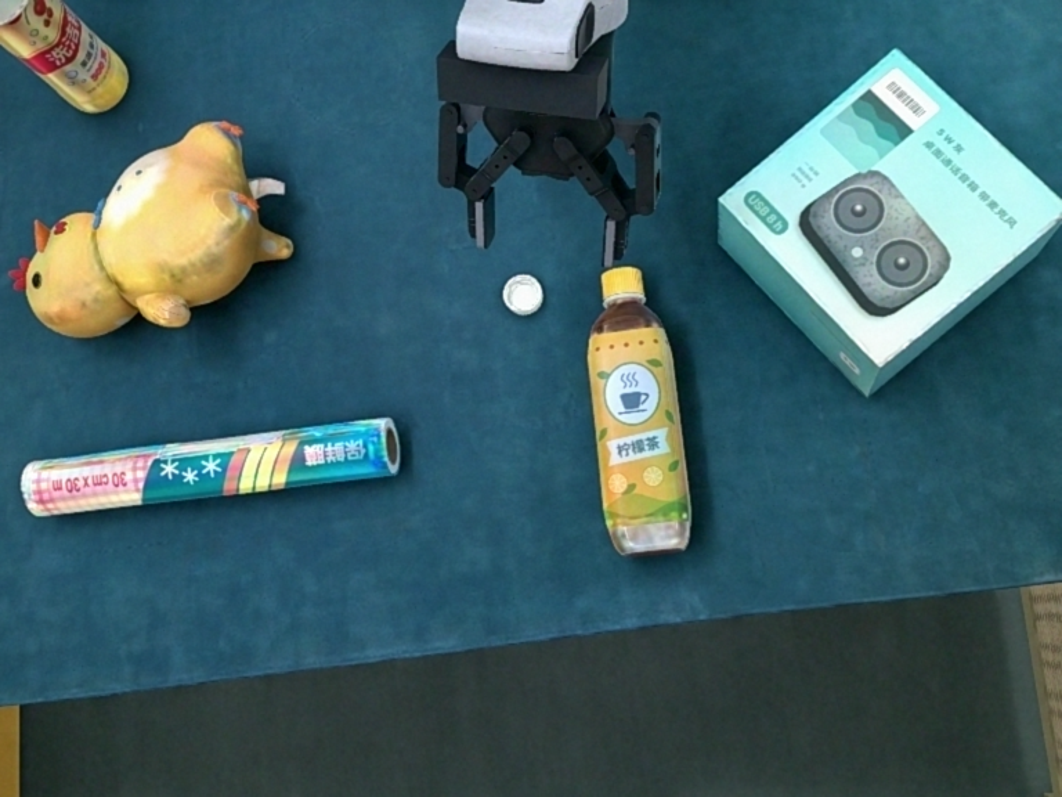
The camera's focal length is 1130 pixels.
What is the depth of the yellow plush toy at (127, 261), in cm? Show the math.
True size: about 20.8 cm
Opposite edges: (37, 316), (267, 178)
Size in the image = sqrt((267 - 37)^2 + (316 - 178)^2) = 268 px
Distance from the camera = focal length * true size / size in the image = 1130 * 20.8 / 268 = 87.7 cm
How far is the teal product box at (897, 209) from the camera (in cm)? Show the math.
True size: about 18.0 cm
Opposite edges: (781, 308), (988, 132)
Size in the image = sqrt((988 - 781)^2 + (308 - 132)^2) = 272 px
Distance from the camera = focal length * true size / size in the image = 1130 * 18.0 / 272 = 74.8 cm
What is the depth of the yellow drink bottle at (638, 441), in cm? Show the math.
True size: about 19.2 cm
Opposite edges: (621, 293), (652, 554)
Size in the image = sqrt((652 - 621)^2 + (554 - 293)^2) = 263 px
Distance from the camera = focal length * true size / size in the image = 1130 * 19.2 / 263 = 82.5 cm
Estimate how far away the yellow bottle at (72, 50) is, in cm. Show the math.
True size: about 5.5 cm
Opposite edges: (44, 79), (91, 32)
Size in the image = sqrt((91 - 44)^2 + (79 - 32)^2) = 66 px
Distance from the camera = focal length * true size / size in the image = 1130 * 5.5 / 66 = 94.2 cm
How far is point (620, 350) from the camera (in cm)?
80.9
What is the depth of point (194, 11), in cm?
100.1
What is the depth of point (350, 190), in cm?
93.9
